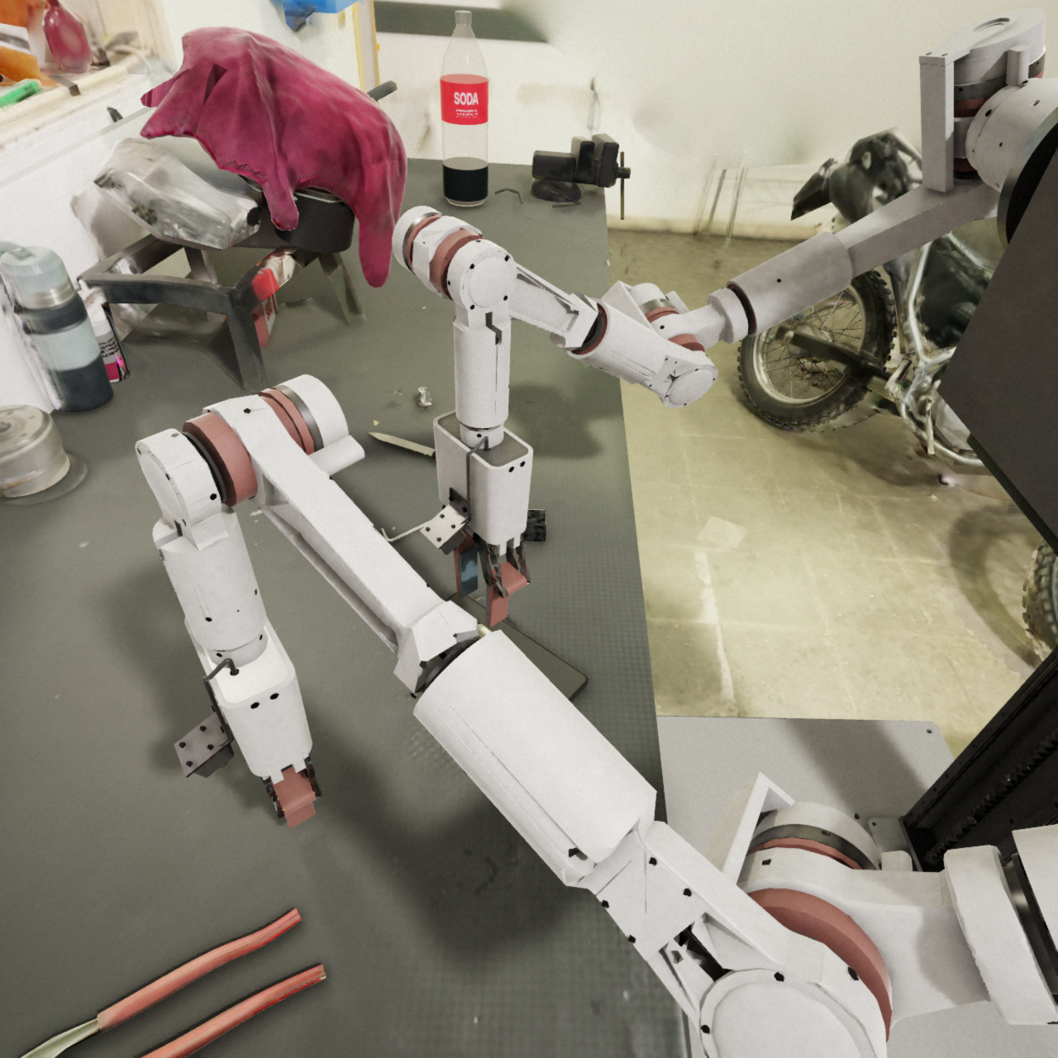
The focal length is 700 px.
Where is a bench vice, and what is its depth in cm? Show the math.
Position in the image: (551, 170)
Edges: (532, 164), (627, 178)
Span in pixels = √((627 − 532)² + (178 − 164)²) = 96 px
Physical span ≈ 24.6 cm
Depth = focal length × physical span / span in pixels = 700 × 24.6 / 96 = 179.4 cm
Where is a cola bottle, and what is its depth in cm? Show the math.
Position in the image: (456, 105)
Edges: (440, 108), (488, 108)
Span in pixels = 488 − 440 = 48 px
Physical span ≈ 10.8 cm
Depth = focal length × physical span / span in pixels = 700 × 10.8 / 48 = 157.5 cm
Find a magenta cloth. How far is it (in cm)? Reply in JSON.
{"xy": [278, 130], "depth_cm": 90.2}
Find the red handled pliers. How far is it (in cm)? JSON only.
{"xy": [245, 944], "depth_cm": 50.1}
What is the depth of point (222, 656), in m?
0.400
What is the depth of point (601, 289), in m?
1.389
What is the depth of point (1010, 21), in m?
0.649
